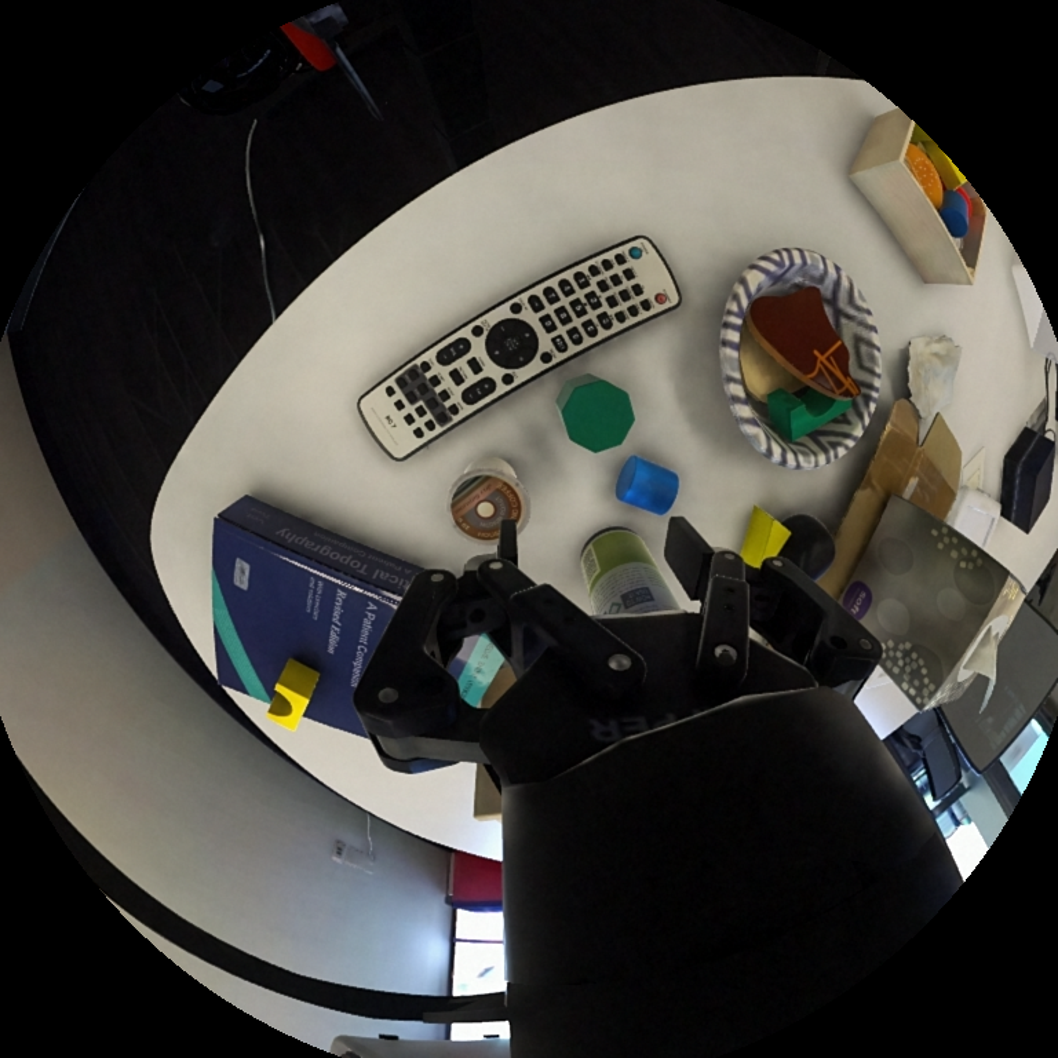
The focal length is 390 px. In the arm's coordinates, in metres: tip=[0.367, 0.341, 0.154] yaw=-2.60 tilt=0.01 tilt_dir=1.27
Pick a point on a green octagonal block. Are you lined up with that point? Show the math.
Green octagonal block: pixel (601, 420)
Where the gripper would land: (568, 470)
Offset right in the image ≈ 0.012 m
Offset up in the image ≈ 0.041 m
Image right, in the arm's axes = (cos(yaw), sin(yaw)) = (cos(-2.60), sin(-2.60)) = (-0.857, -0.516)
Image up, in the arm's axes = (-sin(yaw), cos(yaw)) = (0.516, -0.857)
Move = offset right · image right + offset up · image up = 0.012 · (-0.857, -0.516) + 0.041 · (0.516, -0.857) = (0.011, -0.041) m
New position = tip + move = (0.367, 0.341) + (0.011, -0.041) = (0.378, 0.300) m
Distance to move = √(0.011² + (-0.041)²) = 0.042 m
Lined up (within 0.02 m)? 0.042 ≥ 0.02, so no
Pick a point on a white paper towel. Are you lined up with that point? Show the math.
White paper towel: pixel (925, 387)
Where the gripper would land: (568, 470)
Offset right in the image ≈ 0.359 m
Offset up in the image ≈ 0.104 m
Image right, in the arm's axes = (cos(yaw), sin(yaw)) = (cos(-2.60), sin(-2.60)) = (-0.857, -0.516)
Image up, in the arm's axes = (-sin(yaw), cos(yaw)) = (0.516, -0.857)
Move = offset right · image right + offset up · image up = 0.359 · (-0.857, -0.516) + 0.104 · (0.516, -0.857) = (-0.254, -0.274) m
New position = tip + move = (0.367, 0.341) + (-0.254, -0.274) = (0.113, 0.067) m
Distance to move = √((-0.254)² + (-0.274)²) = 0.374 m
Lined up (within 0.02 m)? 0.374 ≥ 0.02, so no
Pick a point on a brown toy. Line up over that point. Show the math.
Brown toy: pixel (788, 328)
Where the gripper would land: (568, 470)
Offset right in the image ≈ 0.139 m
Offset up in the image ≈ 0.110 m
Image right, in the arm's axes = (cos(yaw), sin(yaw)) = (cos(-2.60), sin(-2.60)) = (-0.857, -0.516)
Image up, in the arm's axes = (-sin(yaw), cos(yaw)) = (0.516, -0.857)
Move = offset right · image right + offset up · image up = 0.139 · (-0.857, -0.516) + 0.110 · (0.516, -0.857) = (-0.062, -0.166) m
New position = tip + move = (0.367, 0.341) + (-0.062, -0.166) = (0.305, 0.175) m
Distance to move = √((-0.062)² + (-0.166)²) = 0.177 m
Lined up before moving (within 0.02 m)? 0.177 ≥ 0.02, so no
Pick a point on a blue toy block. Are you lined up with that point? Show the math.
Blue toy block: pixel (660, 481)
Where the gripper would land: (568, 470)
Offset right in the image ≈ 0.056 m
Offset up in the image ≈ 0.001 m
Image right, in the arm's axes = (cos(yaw), sin(yaw)) = (cos(-2.60), sin(-2.60)) = (-0.857, -0.516)
Image up, in the arm's axes = (-sin(yaw), cos(yaw)) = (0.516, -0.857)
Move = offset right · image right + offset up · image up = 0.056 · (-0.857, -0.516) + 0.001 · (0.516, -0.857) = (-0.047, -0.030) m
New position = tip + move = (0.367, 0.341) + (-0.047, -0.030) = (0.320, 0.311) m
Distance to move = √((-0.047)² + (-0.030)²) = 0.056 m
Lined up (within 0.02 m)? 0.056 ≥ 0.02, so no
